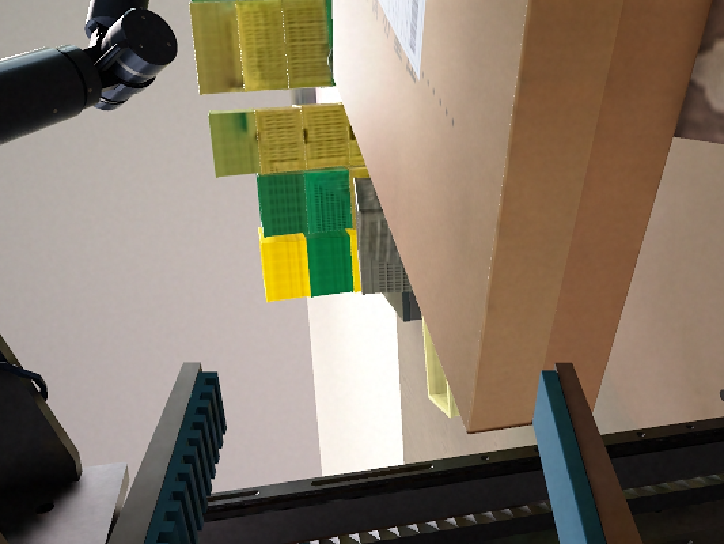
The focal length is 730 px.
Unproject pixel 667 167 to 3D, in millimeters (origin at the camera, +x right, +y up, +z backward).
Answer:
(680, 231, -1600)

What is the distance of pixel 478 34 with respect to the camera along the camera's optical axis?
31.2cm

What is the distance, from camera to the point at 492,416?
0.391 meters

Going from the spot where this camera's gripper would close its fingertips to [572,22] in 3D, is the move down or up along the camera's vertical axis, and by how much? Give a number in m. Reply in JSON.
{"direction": "up", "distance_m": 0.117}

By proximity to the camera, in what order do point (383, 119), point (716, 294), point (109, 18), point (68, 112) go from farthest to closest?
1. point (716, 294)
2. point (109, 18)
3. point (68, 112)
4. point (383, 119)

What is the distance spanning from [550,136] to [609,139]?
27mm

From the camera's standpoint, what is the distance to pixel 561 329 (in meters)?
0.361

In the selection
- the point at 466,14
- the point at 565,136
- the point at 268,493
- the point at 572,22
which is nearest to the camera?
the point at 572,22

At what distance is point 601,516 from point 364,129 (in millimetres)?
531

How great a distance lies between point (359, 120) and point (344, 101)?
0.087 metres

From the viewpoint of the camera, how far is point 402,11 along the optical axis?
1.456ft

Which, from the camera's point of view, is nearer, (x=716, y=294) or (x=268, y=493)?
(x=268, y=493)

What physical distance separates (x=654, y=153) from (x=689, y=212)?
135.9 cm

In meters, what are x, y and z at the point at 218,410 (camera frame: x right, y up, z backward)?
(-0.029, -0.028, -0.149)

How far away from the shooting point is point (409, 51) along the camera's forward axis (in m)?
0.437

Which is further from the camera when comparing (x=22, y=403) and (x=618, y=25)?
(x=22, y=403)

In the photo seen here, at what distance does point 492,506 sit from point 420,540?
3.50 inches

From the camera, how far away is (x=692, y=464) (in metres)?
0.532

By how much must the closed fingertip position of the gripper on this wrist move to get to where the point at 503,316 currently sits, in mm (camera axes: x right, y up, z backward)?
(64, 5, -194)

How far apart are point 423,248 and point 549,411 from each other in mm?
317

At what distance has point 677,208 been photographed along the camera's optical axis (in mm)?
1579

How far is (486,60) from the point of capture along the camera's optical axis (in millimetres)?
306

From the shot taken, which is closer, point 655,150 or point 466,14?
point 655,150

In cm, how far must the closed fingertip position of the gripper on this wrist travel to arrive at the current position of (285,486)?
36.4

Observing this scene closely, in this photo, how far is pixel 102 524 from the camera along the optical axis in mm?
412

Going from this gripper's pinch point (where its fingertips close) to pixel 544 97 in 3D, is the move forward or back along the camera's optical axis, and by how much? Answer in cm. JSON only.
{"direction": "forward", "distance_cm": 12.7}

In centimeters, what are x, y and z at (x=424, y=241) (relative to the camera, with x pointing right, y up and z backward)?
(3.9, 1.9, -44.9)
